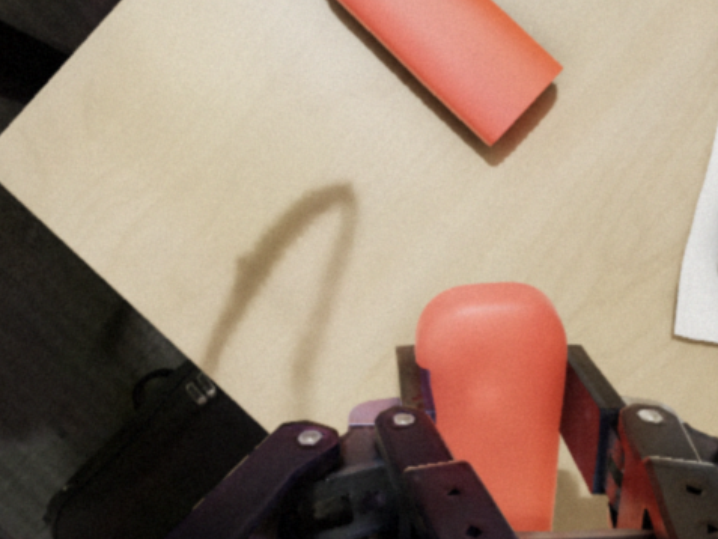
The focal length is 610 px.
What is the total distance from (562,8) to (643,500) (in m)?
0.207

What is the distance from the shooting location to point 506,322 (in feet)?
0.465

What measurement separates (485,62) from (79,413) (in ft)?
3.443

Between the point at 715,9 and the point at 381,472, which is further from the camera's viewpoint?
the point at 715,9

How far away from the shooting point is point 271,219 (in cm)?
25.8

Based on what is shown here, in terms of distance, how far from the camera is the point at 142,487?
824 millimetres

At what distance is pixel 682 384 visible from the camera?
25.2cm

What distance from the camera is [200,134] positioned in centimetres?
25.7

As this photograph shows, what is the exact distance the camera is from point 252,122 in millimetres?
255

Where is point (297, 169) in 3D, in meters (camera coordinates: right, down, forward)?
(-0.025, -0.042, 0.256)

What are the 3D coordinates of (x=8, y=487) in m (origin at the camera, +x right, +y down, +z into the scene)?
(-0.603, 0.375, 1.094)

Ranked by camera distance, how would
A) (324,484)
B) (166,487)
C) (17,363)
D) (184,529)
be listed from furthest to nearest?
(17,363), (166,487), (324,484), (184,529)

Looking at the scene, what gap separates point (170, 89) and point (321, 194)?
0.249 feet

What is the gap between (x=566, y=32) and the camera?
9.63 inches

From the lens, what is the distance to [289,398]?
0.263 meters

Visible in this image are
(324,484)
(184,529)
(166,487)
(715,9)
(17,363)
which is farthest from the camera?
(17,363)

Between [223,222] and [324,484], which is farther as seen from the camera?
[223,222]

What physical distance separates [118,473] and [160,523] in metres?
0.090

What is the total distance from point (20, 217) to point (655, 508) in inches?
45.33

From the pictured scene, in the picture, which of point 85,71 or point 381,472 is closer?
point 381,472

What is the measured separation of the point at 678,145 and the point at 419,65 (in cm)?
11.2

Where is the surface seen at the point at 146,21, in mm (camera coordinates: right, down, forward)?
(-87, -102, 255)

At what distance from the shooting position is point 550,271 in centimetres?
25.2
